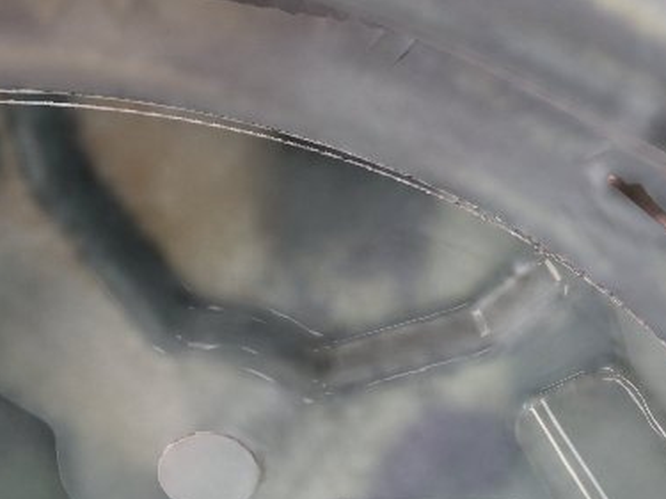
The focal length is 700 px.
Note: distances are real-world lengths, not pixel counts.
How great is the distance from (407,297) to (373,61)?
12.0 cm

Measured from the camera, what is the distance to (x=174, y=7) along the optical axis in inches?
2.62

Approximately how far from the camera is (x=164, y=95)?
2.87 inches

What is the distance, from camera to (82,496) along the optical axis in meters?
0.188

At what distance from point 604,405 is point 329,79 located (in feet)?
0.414

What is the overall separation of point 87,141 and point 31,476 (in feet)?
0.335

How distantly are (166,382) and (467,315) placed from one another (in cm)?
7.8

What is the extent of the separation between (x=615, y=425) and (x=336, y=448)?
70 millimetres

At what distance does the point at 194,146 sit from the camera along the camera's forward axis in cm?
16.8

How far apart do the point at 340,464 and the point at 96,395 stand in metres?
0.064

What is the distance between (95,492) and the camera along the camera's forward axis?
0.614 ft

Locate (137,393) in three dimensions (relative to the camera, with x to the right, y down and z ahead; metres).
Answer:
(-0.048, 0.035, 0.175)

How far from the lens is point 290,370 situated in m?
0.176

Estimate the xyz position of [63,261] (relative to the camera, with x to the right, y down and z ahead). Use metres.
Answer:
(-0.060, 0.003, 0.162)

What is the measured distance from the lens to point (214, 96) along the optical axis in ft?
0.237

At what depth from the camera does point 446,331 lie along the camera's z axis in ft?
0.589

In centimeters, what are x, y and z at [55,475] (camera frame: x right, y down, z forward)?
(-7.9, 6.5, 20.5)

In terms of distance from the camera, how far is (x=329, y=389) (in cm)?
17.7
